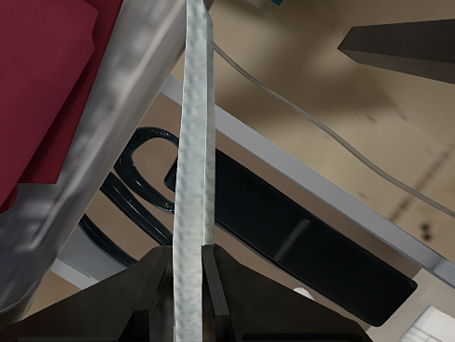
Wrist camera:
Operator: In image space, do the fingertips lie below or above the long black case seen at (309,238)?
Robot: In the picture, the fingertips are below the long black case seen at (309,238).
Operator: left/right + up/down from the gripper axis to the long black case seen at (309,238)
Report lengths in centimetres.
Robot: Move the gripper 6.4cm right and 1.1cm down.
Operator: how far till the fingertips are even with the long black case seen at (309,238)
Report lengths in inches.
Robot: About 4.9in along the axis.
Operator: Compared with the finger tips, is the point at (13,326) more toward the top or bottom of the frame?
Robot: The point at (13,326) is closer to the bottom edge than the finger tips.
